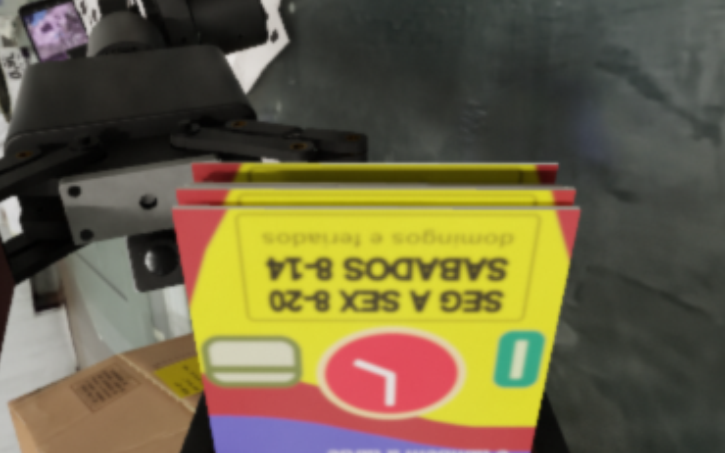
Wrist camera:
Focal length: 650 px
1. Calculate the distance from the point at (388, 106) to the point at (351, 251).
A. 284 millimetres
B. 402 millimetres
B
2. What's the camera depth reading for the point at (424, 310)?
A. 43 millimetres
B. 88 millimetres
B
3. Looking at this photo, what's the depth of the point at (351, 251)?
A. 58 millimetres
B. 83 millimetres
B
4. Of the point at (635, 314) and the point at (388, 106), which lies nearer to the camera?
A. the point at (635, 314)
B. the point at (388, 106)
A
